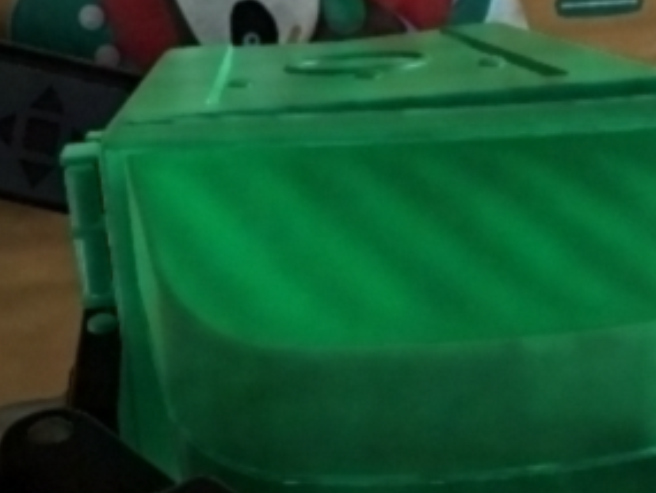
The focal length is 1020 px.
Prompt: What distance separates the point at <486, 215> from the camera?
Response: about 11.6 cm

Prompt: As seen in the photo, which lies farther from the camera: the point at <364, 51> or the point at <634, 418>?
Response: the point at <364, 51>

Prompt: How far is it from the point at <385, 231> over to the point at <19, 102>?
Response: about 13.7 cm

